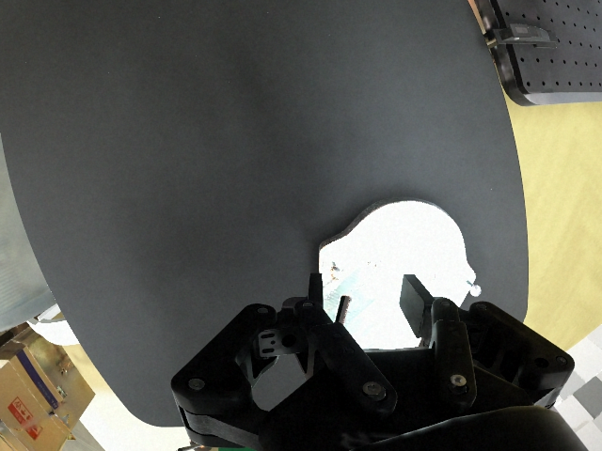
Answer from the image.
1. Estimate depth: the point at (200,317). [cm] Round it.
33
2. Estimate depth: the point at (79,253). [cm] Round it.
31
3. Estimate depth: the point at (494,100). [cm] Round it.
26
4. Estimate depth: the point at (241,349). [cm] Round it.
9
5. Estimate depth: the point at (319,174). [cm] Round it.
29
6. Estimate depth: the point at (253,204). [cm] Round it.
30
